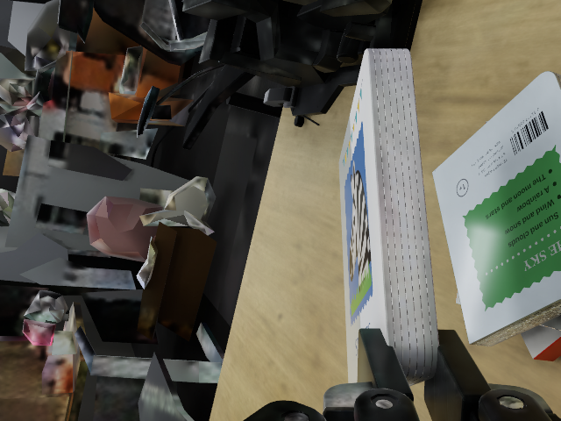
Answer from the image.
Which is nearest the camera out of the spot at pixel (470, 156) and the spot at pixel (330, 274)?
spot at pixel (470, 156)
depth of the spot at pixel (534, 375)
Give it in metres. Just the number.
0.30
In this picture, how far from the camera is the spot at pixel (551, 389), in metres? Just the number.
0.29
For the spot at pixel (359, 290) and the spot at pixel (375, 222), which is farther from the camera?
spot at pixel (359, 290)
Checking: how far is the spot at pixel (288, 130) from my camera right now, in metres? Just the number.
0.65
What is the Euclidean distance between the spot at pixel (470, 156) and the spot at pixel (551, 389), in metres? Just the number.
0.12
